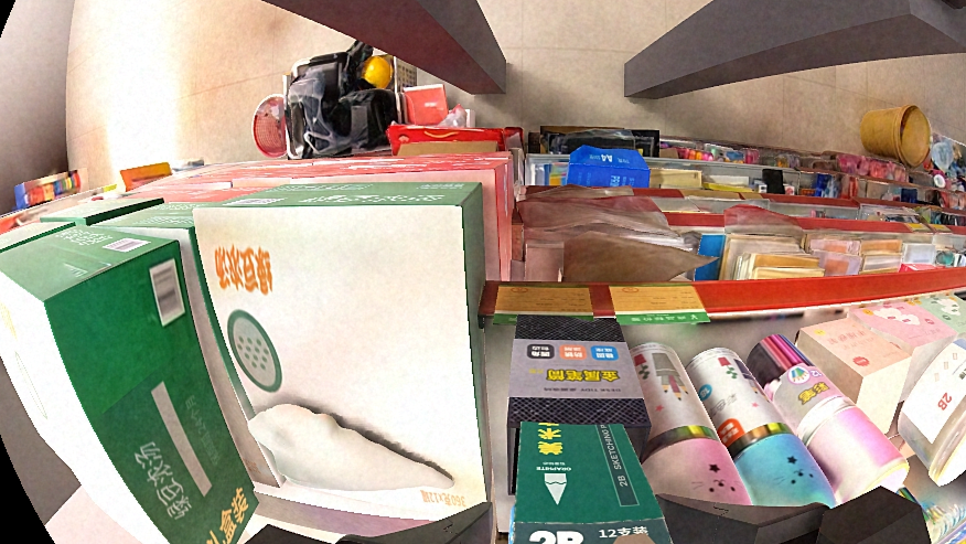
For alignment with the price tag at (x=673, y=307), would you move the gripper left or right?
Right
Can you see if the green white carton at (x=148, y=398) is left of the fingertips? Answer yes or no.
Yes
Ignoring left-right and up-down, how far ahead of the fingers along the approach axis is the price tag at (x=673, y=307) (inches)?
Roughly 5.2in
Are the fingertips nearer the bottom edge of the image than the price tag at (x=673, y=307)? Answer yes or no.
Yes
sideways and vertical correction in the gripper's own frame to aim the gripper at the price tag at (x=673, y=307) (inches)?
3.5in right, 3.1in up
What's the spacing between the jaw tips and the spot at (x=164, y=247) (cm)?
Roughly 30.5cm
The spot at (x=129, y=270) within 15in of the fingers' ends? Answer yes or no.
Yes
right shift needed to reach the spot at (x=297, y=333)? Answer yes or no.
No
